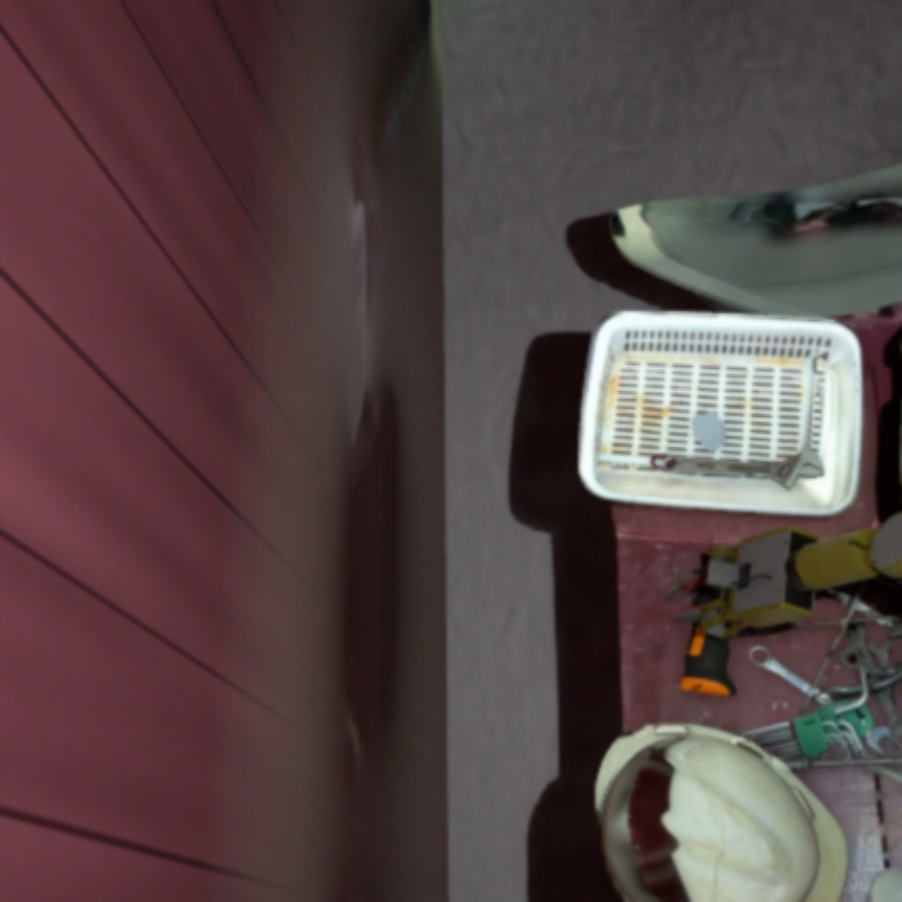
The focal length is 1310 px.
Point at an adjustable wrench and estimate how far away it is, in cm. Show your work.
Location: (773, 470)
Edges: (674, 472), (824, 470)
Apparent size = sqrt((824 - 674)^2 + (472 - 470)^2) = 150 px
Physical size ≈ 18.3 cm
Distance from the camera = focal length * physical size / apparent size = 1310 * 18.3 / 150 = 159.8 cm
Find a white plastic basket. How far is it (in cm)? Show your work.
Location: (752, 378)
Edges: (582, 405), (861, 420)
Apparent size = sqrt((861 - 582)^2 + (420 - 405)^2) = 279 px
Physical size ≈ 33.4 cm
Distance from the camera = focal length * physical size / apparent size = 1310 * 33.4 / 279 = 156.8 cm
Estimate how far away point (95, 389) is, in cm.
112.7
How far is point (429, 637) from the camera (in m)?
2.497
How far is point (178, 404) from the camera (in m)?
1.316
